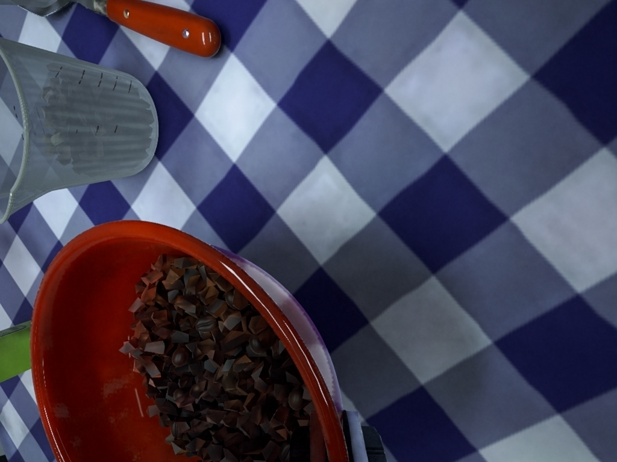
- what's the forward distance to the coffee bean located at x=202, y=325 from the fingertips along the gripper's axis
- Around 3.1 centimetres to go.
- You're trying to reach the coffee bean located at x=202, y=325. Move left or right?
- I'd say left.
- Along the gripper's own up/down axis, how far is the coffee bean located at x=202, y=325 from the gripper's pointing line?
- Go 3.0 centimetres up.
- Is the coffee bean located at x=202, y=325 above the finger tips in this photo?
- Yes.
